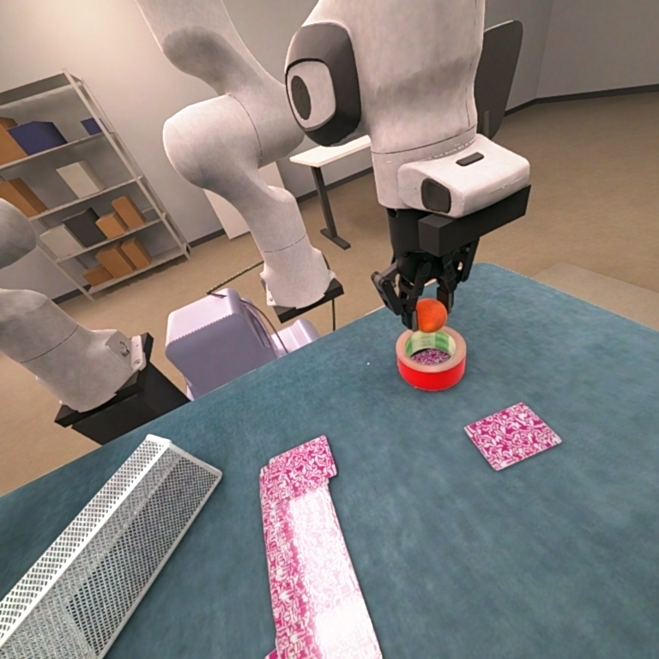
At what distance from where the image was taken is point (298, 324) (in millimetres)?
1180

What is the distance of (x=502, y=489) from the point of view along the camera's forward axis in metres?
0.300

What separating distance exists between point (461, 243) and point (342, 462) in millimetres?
303

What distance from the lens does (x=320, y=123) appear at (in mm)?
247

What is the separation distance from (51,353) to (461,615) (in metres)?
0.705

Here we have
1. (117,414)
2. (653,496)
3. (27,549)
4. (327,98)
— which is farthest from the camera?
(117,414)

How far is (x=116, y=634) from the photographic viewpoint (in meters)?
0.291

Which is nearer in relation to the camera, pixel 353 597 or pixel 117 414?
pixel 353 597

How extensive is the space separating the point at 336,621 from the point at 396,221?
390 millimetres

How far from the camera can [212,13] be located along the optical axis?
1.203 feet

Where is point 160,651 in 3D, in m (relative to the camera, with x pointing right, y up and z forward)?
(-0.173, -0.329, 0.276)

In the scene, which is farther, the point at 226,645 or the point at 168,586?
the point at 168,586

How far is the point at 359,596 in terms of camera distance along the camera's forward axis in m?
0.265

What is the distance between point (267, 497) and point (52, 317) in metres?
0.505

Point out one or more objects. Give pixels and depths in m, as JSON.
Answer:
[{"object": "red tape roll", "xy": [444, 336], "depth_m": 0.433}, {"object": "white mesh holder", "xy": [56, 606], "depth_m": 0.242}, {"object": "pink spread cards", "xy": [317, 584], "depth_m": 0.280}]

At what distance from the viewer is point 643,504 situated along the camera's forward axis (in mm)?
263

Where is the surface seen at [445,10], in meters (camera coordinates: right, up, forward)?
(0.071, 0.193, 0.164)

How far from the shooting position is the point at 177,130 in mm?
388
